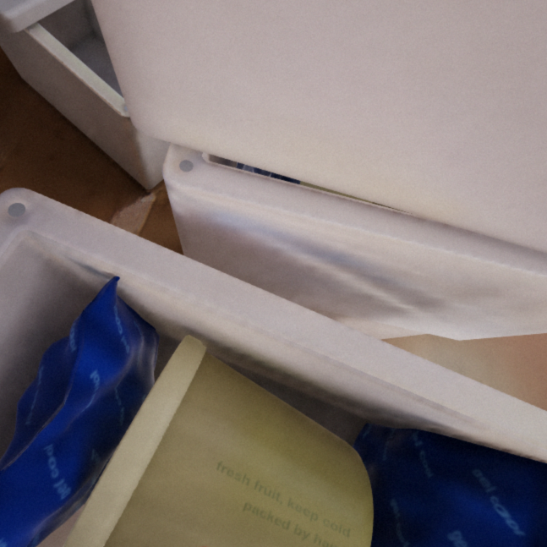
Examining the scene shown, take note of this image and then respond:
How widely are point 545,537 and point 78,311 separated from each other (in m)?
0.222

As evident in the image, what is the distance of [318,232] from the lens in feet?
0.468

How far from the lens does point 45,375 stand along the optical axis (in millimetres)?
120

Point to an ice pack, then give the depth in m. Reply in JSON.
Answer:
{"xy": [47, 462], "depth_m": 0.113}

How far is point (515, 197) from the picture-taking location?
11.8cm

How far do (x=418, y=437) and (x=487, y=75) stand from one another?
167mm

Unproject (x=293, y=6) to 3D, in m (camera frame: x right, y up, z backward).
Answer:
(0.004, 0.058, -0.072)

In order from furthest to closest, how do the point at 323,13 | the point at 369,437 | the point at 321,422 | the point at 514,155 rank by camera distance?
the point at 321,422 > the point at 369,437 > the point at 514,155 > the point at 323,13

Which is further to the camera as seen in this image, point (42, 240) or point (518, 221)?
point (518, 221)

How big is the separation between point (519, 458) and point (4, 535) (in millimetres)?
189

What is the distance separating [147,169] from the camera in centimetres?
39.7

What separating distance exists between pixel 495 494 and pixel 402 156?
14.1cm

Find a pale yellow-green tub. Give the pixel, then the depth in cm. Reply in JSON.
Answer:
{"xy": [205, 524], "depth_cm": 12.8}

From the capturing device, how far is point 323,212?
0.440 ft

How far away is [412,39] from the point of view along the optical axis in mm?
74

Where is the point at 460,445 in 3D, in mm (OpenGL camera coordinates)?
(87, -81, -163)

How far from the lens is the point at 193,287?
0.376 feet

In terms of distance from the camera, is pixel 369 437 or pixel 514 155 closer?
pixel 514 155

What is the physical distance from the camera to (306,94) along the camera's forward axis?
0.093 meters
